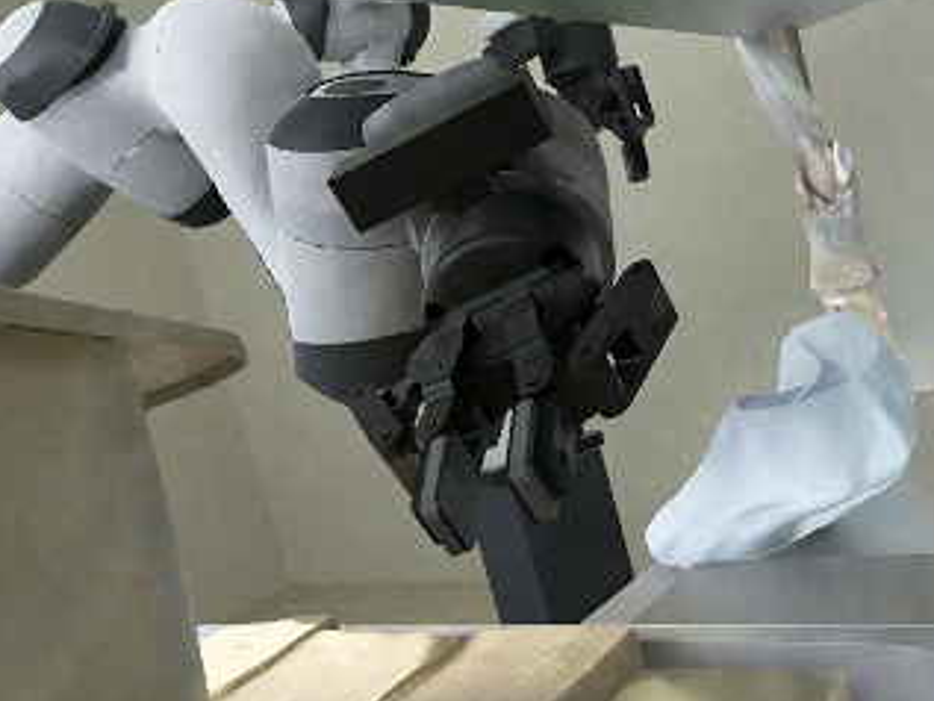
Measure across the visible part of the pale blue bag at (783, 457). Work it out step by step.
Physical span: about 11.2 cm
Endpoints: (726, 412), (848, 509)
Span in pixels = sqrt((848 - 726)^2 + (509 - 412)^2) = 156 px
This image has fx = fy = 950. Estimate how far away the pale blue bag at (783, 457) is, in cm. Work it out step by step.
Depth = focal length * physical span / span in pixels = 950 * 11.2 / 156 = 68.2 cm
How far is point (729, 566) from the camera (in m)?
0.652
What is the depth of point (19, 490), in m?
0.149
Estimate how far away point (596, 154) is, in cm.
49.2
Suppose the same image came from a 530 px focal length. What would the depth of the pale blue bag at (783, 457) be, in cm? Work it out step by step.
Depth = focal length * physical span / span in pixels = 530 * 11.2 / 156 = 38.1 cm
